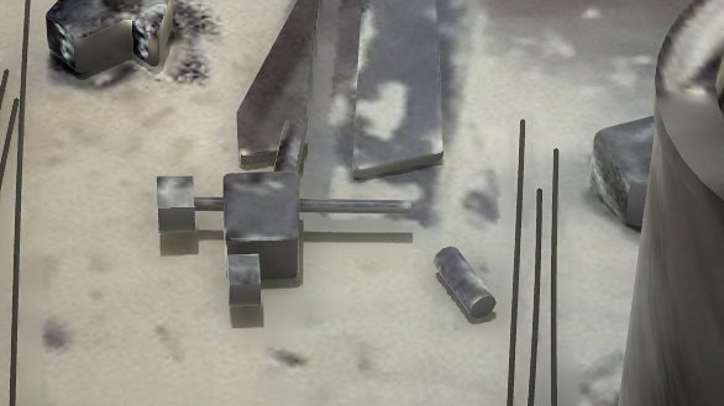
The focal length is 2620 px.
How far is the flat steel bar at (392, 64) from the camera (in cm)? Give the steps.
Actual size ≈ 2.4 cm
Opposite edges: (358, 63), (439, 67)
Size in the image = √((439 - 358)² + (67 - 63)²) = 81 px
Depth = focal length × actual size / size in the image = 2620 × 2.4 / 81 = 77.6 cm
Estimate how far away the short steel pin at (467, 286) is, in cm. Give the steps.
Actual size ≈ 2.2 cm
Opposite edges: (440, 250), (487, 313)
Size in the image = √((487 - 440)² + (313 - 250)²) = 79 px
Depth = focal length × actual size / size in the image = 2620 × 2.2 / 79 = 73.0 cm
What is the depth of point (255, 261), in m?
0.697
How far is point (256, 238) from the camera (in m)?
0.704
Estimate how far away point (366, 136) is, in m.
0.754
